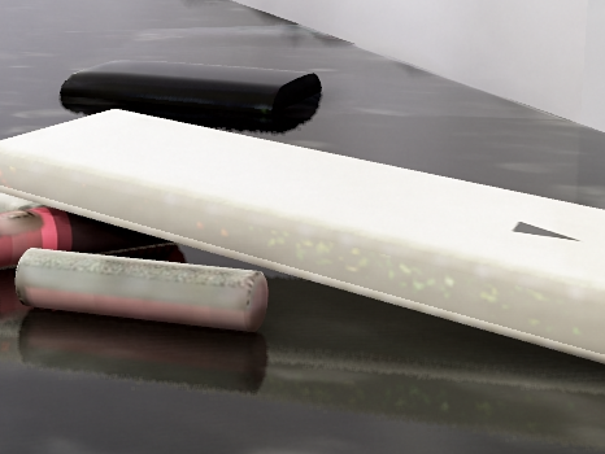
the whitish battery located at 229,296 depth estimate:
251mm
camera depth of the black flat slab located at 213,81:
452mm
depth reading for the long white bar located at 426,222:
264mm
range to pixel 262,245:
265mm
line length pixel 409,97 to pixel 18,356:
246mm
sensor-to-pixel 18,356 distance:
244mm
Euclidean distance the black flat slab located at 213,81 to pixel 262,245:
194mm
